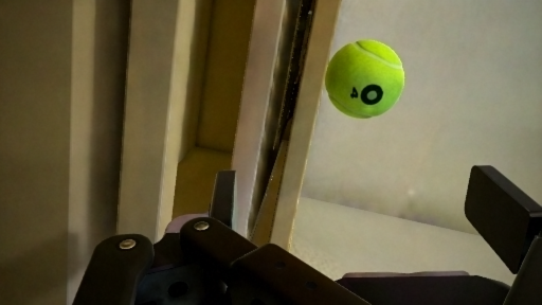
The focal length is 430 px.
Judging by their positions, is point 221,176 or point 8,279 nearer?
point 221,176

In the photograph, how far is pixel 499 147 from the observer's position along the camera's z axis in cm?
88.0

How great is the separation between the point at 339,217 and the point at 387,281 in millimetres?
804

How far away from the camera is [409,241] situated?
0.838 metres

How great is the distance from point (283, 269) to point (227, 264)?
0.015 metres

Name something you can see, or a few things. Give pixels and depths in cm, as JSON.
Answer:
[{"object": "yellow green ball", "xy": [375, 83], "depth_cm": 33.6}]

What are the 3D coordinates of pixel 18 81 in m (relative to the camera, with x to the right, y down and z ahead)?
(-0.106, -0.030, 0.179)

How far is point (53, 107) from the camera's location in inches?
7.11

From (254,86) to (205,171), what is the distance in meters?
0.313

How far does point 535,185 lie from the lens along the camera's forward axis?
2.933 feet

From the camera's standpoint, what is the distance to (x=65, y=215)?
0.196 metres

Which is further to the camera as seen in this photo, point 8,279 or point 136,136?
point 8,279

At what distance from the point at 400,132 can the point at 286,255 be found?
84.6 cm

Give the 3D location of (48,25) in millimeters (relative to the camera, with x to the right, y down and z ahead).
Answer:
(-89, -50, 170)

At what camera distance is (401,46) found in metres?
0.847

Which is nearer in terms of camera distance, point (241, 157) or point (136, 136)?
point (136, 136)

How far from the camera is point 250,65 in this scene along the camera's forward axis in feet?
1.053

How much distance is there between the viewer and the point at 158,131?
0.178 m
